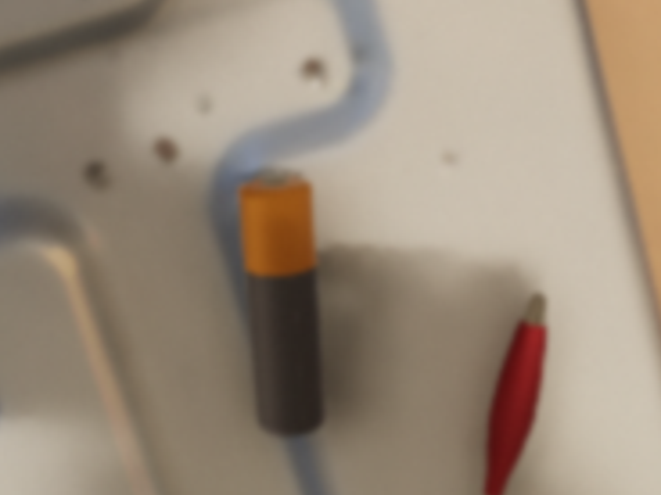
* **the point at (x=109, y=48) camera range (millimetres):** 169
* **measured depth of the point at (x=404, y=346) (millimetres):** 184
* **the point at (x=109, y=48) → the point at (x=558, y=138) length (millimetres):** 89
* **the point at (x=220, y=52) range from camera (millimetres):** 170
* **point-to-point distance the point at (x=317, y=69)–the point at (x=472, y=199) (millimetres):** 39
